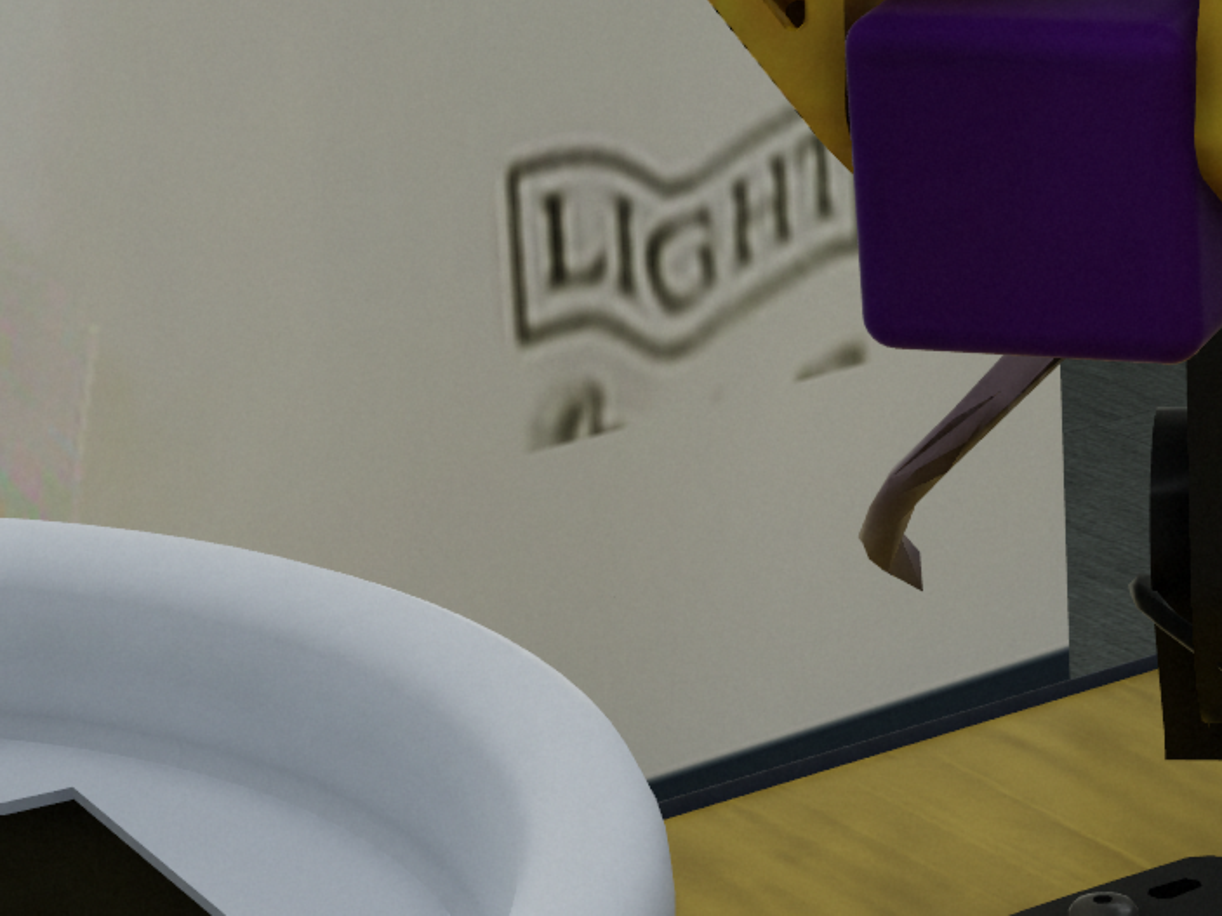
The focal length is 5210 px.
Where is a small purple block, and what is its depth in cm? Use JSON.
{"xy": [974, 240], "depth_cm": 42.8}
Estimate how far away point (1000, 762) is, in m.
1.010
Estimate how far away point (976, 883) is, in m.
0.954
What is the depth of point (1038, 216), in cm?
42.6
